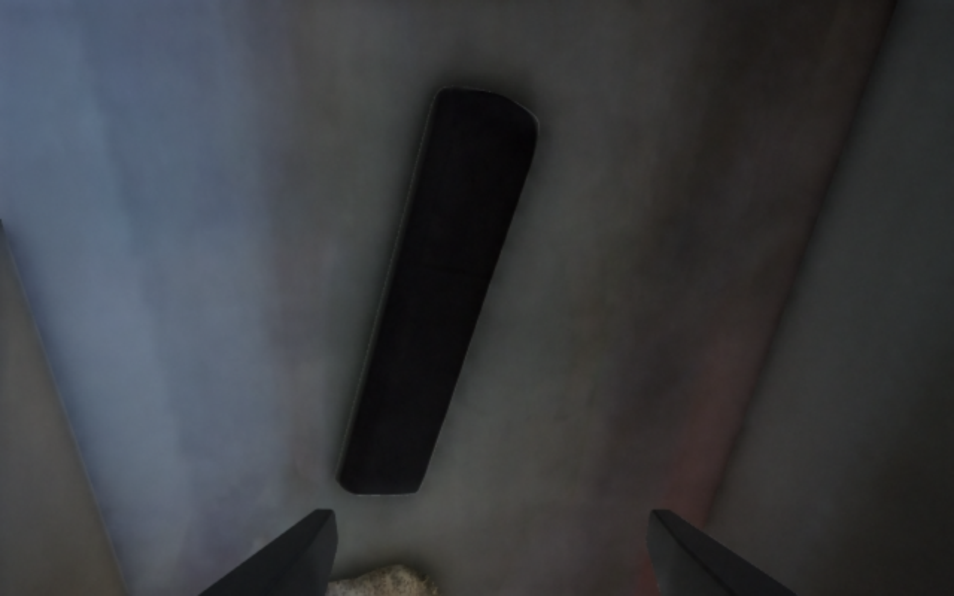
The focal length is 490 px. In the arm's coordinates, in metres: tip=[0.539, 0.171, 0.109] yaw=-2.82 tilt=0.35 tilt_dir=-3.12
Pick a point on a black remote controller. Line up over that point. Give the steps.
Black remote controller: pixel (464, 243)
Where the gripper would land: (386, 280)
Gap right in the image: about 0.031 m
Gap up in the image: about 0.021 m
Image right, in the arm's axes = (cos(yaw), sin(yaw)) = (cos(-2.82), sin(-2.82)) = (-0.949, -0.316)
Image up, in the arm's axes = (-sin(yaw), cos(yaw)) = (0.316, -0.949)
Move = gap right * image right + gap up * image up = 0.031 * (-0.949, -0.316) + 0.021 * (0.316, -0.949) = (-0.023, -0.030) m
New position = tip + move = (0.539, 0.171) + (-0.023, -0.030) = (0.516, 0.141) m
Length of the move = sqrt((-0.023)^2 + (-0.030)^2) = 0.038 m
Lined up before the move (within 0.02 m)? 0.038 >= 0.02, so no
